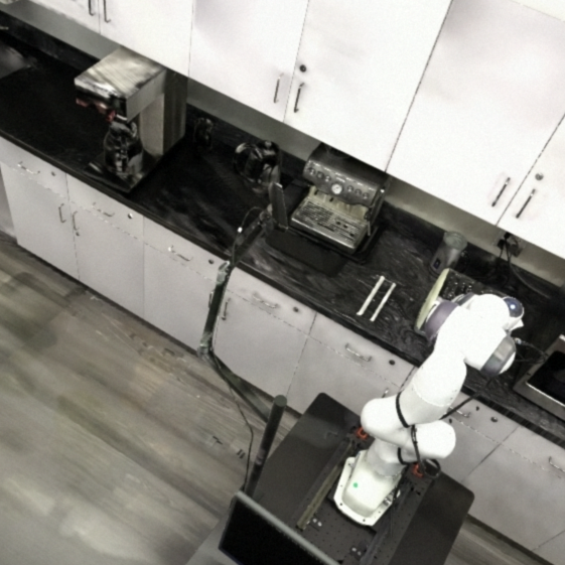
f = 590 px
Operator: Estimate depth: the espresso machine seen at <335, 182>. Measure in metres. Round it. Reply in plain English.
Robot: That's 2.2m.
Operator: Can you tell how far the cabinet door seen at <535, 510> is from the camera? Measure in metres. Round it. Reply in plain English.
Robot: The cabinet door seen at <535, 510> sits about 2.3m away.
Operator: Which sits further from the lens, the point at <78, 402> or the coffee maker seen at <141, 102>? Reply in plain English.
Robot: The point at <78, 402> is more distant.
